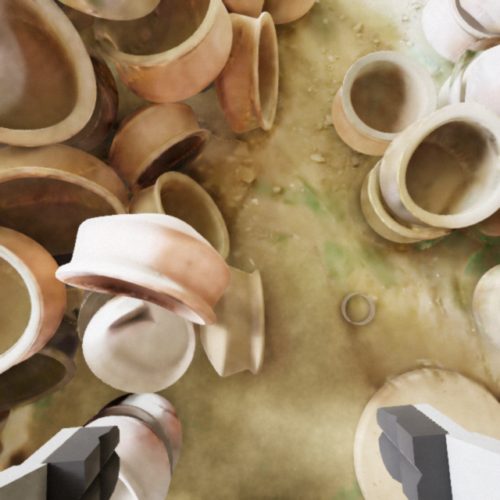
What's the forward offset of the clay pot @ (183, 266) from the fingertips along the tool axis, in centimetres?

9.8

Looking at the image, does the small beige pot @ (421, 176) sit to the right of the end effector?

yes

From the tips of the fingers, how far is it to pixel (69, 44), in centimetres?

33.1

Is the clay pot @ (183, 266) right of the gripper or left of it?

left

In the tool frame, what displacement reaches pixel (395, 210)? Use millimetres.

right 199 / up 133 / forward 242

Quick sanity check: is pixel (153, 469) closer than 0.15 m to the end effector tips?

no

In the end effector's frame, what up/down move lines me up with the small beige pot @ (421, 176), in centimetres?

up 18.4

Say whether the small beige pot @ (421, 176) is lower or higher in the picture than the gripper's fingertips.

higher

